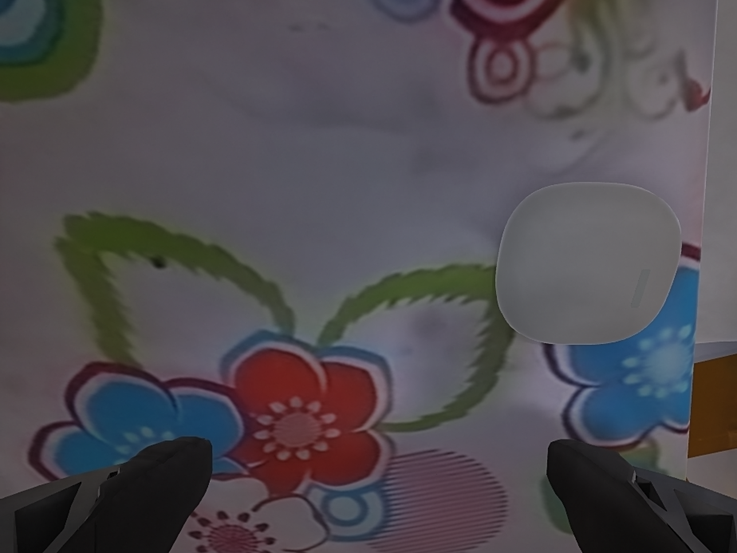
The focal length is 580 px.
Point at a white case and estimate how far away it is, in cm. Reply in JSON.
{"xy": [581, 249], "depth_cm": 14.3}
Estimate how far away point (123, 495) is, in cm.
8.2
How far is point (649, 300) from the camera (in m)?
0.153
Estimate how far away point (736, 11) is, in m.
0.311
